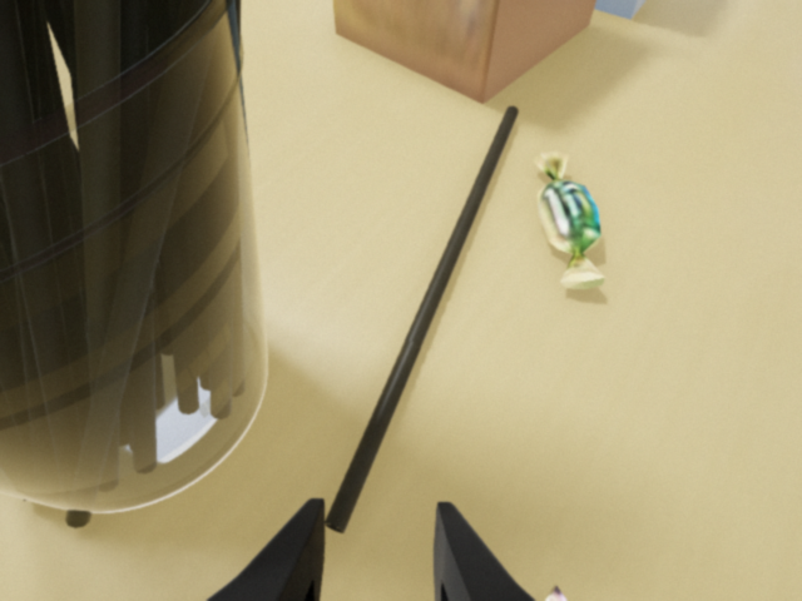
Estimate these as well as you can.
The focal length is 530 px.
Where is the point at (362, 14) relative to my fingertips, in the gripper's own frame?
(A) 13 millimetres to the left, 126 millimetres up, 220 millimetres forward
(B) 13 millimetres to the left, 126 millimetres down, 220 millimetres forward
(A) 13 millimetres to the left, 126 millimetres up, 220 millimetres forward
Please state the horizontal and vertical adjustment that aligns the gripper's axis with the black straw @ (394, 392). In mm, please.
3 millimetres to the right, 0 millimetres up
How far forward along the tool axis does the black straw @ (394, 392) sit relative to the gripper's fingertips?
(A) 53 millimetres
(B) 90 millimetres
(A) 53 millimetres
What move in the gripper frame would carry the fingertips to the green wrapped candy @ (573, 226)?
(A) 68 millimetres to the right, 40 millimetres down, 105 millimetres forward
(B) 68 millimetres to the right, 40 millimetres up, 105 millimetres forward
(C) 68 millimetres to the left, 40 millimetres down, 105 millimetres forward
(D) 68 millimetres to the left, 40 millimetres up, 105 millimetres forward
(B) 68 millimetres to the right, 40 millimetres up, 105 millimetres forward
